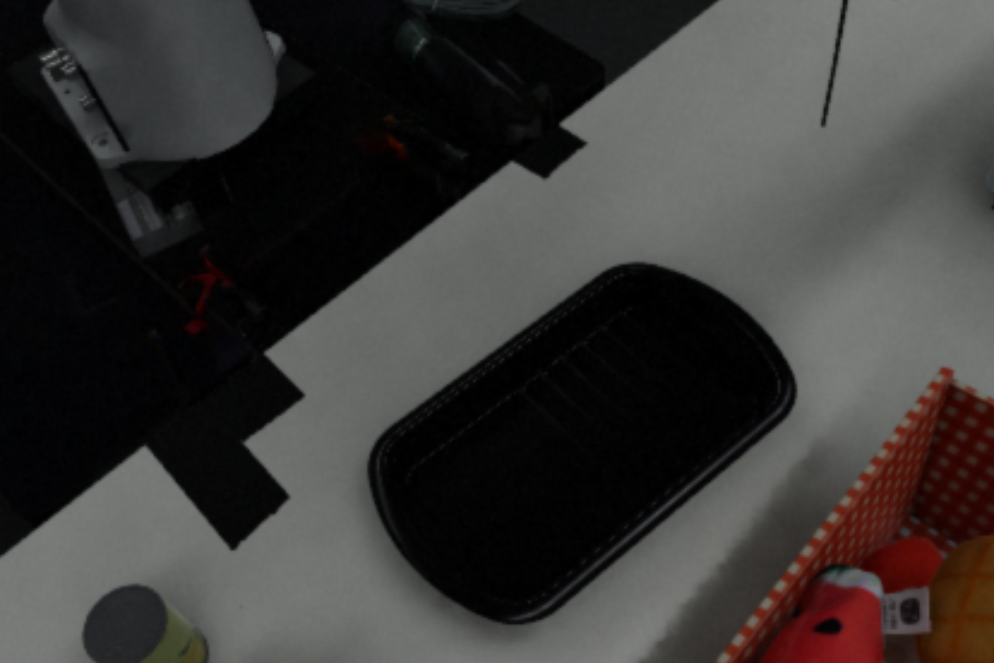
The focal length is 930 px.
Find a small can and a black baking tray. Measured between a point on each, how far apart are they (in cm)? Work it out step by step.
Small can: pixel (140, 642), depth ≈ 46.9 cm
Black baking tray: pixel (596, 371), depth ≈ 59.5 cm
Difference in the image plane ≈ 28.5 cm
Depth difference = 59.5 - 46.9 = 12.6 cm
Distance = √(difference in the image plane² + depth difference²) = √(28.5² + 12.6²) = 31.2 cm
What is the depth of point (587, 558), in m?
0.50
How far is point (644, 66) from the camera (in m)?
0.75
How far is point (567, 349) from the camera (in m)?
0.60
